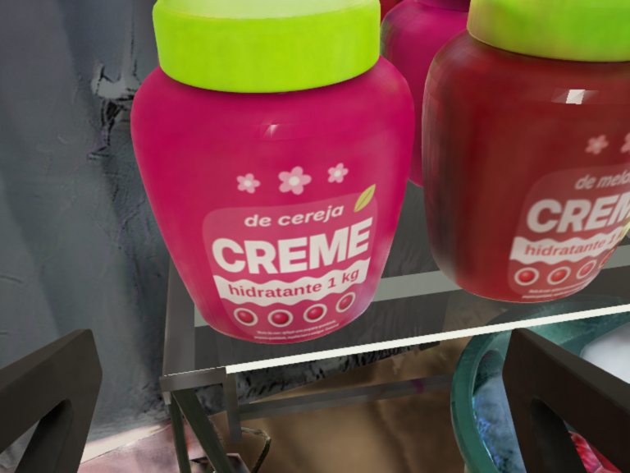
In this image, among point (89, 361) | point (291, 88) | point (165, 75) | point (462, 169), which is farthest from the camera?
point (462, 169)

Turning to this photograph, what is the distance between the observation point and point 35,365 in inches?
3.55

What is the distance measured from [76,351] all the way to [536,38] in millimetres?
194

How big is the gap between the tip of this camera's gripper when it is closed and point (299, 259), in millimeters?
100

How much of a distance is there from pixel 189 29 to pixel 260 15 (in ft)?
0.079

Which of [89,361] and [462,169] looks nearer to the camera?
[89,361]

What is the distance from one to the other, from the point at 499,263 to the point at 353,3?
0.141 metres

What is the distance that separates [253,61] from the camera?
0.570 feet

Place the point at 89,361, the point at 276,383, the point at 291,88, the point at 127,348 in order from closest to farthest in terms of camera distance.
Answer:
the point at 89,361 → the point at 291,88 → the point at 127,348 → the point at 276,383

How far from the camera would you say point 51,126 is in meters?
0.657

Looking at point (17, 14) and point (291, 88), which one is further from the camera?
point (17, 14)

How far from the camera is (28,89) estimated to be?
625 millimetres

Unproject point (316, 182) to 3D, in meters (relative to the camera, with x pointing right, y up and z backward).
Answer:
(0.000, 0.020, -0.193)

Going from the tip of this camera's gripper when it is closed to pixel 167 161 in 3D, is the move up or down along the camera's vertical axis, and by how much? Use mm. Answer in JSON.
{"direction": "up", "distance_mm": 53}

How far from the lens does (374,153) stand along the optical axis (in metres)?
0.199

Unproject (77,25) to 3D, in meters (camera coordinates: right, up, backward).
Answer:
(-0.274, 0.244, -0.609)

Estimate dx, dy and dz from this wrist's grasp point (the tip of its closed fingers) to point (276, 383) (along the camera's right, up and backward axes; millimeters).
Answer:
(-76, -277, -972)

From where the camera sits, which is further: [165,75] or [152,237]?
[152,237]

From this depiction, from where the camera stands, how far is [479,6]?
224mm

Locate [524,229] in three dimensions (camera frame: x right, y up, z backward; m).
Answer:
(0.095, 0.003, -0.239)

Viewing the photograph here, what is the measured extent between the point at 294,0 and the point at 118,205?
61.7cm

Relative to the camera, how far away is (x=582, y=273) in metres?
0.264

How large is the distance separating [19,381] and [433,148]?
207 mm

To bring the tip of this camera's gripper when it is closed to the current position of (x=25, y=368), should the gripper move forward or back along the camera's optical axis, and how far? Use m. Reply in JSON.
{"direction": "back", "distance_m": 0.027}

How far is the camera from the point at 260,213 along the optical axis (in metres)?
0.198

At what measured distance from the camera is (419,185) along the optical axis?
375mm

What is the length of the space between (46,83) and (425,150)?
542 millimetres
